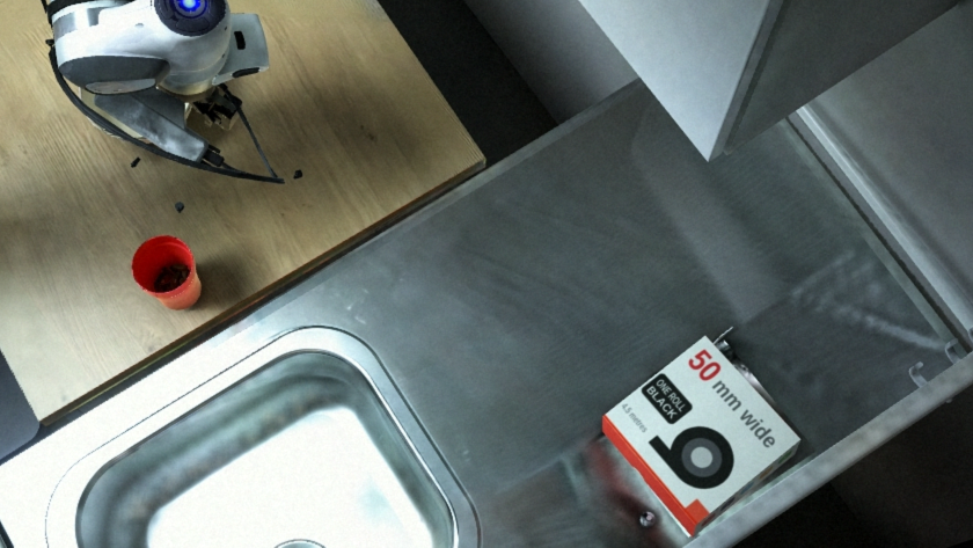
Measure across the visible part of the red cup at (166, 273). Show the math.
Physical size: about 7.6 cm
Opposite edges: (148, 293), (190, 250)
Apparent size = sqrt((190 - 148)^2 + (293 - 250)^2) = 60 px
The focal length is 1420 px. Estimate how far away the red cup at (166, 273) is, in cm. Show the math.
Distance = focal length * physical size / apparent size = 1420 * 7.6 / 60 = 179.9 cm
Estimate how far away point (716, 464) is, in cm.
162.4
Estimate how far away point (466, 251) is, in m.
1.808
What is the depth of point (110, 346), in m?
1.764
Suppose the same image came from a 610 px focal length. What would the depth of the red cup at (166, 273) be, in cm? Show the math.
Distance = focal length * physical size / apparent size = 610 * 7.6 / 60 = 77.3 cm
